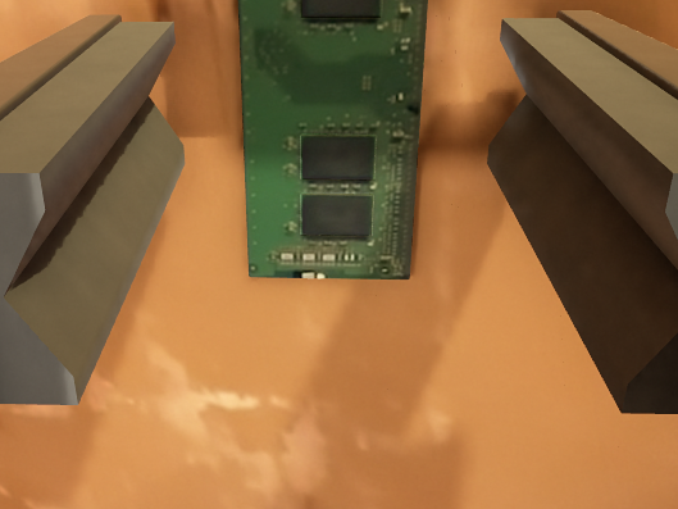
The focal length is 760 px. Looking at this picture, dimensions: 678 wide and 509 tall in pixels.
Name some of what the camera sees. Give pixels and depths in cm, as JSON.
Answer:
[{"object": "green ram module", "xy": [358, 5], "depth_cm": 11.2}]

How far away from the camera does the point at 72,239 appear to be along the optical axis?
0.232 ft

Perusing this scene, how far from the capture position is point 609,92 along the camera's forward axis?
71mm

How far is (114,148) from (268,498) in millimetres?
99

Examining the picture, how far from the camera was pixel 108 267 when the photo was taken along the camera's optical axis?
0.075 metres

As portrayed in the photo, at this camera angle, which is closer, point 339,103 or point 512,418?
point 339,103

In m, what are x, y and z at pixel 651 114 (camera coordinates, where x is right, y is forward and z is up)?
(0.026, 0.066, 0.012)

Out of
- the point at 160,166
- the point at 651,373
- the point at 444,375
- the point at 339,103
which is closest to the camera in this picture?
the point at 651,373

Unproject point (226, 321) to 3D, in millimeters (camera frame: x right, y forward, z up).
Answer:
(-21, 141, -12)

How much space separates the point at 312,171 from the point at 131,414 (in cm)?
6.5

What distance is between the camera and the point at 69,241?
7.0cm

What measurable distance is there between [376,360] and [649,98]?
0.086 metres

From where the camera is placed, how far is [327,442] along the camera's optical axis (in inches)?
6.11

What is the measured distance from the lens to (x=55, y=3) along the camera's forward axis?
11.3 cm

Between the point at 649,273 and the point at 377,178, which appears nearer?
the point at 649,273

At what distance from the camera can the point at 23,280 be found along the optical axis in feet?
0.201

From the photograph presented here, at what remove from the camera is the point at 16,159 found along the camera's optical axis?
2.18 inches

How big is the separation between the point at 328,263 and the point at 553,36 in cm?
5.7
